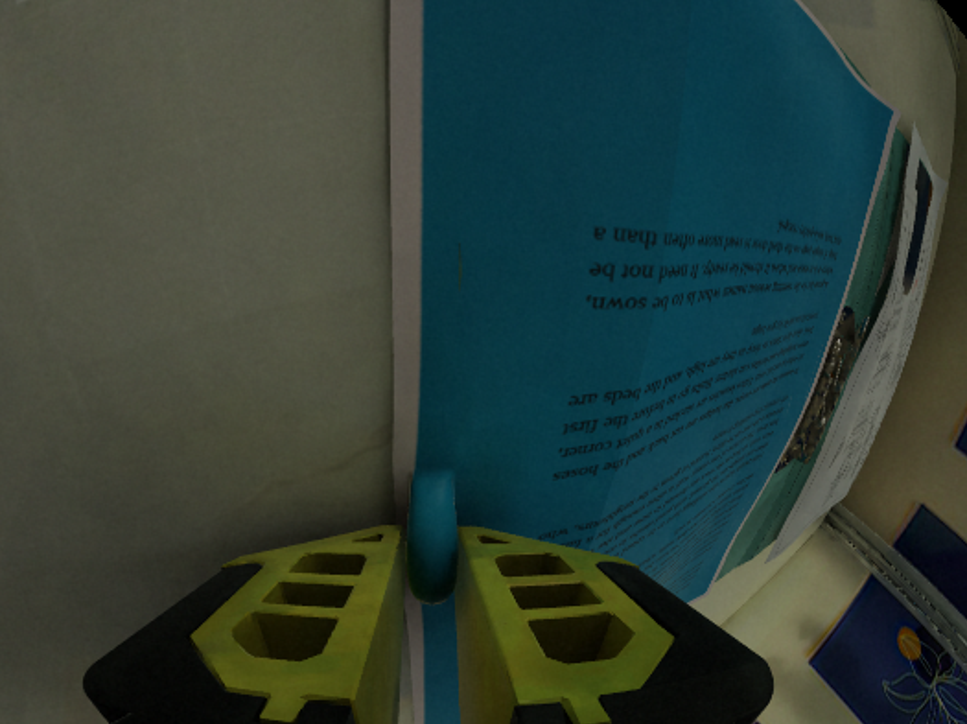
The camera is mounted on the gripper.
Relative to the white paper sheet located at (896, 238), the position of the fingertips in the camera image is lower.
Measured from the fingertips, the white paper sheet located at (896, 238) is 31.1 cm away.
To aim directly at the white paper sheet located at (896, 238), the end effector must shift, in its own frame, up.
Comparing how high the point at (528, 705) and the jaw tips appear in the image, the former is lower.
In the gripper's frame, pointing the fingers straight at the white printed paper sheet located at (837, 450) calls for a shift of 29.6 cm right and 5.0 cm down.
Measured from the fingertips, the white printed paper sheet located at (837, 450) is 32.8 cm away.
